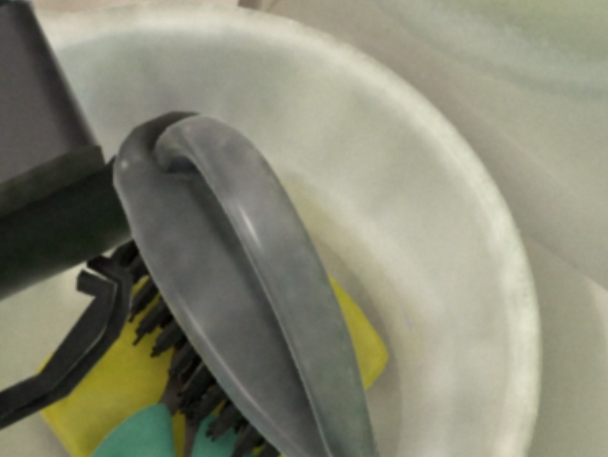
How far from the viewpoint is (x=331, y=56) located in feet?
3.238

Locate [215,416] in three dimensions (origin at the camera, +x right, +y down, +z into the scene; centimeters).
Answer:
(-2.7, 5.7, 100.8)

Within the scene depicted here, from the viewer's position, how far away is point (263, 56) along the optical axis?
0.996 m

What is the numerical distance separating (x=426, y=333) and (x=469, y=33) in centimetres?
11.4

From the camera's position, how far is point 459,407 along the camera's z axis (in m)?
1.001

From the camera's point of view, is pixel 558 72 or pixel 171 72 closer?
pixel 558 72

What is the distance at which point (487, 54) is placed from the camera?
95.6cm

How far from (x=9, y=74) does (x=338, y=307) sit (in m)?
0.261

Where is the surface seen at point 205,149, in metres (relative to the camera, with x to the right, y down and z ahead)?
(-0.028, -0.022, 0.956)

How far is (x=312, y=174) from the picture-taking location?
1.033 meters

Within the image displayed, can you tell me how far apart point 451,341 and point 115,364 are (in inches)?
4.02

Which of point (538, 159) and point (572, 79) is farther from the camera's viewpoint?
point (538, 159)

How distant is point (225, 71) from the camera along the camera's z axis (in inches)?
39.63

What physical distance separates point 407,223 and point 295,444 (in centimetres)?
8.7

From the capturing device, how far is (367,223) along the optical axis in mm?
1032

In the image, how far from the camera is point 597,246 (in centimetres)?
102.8

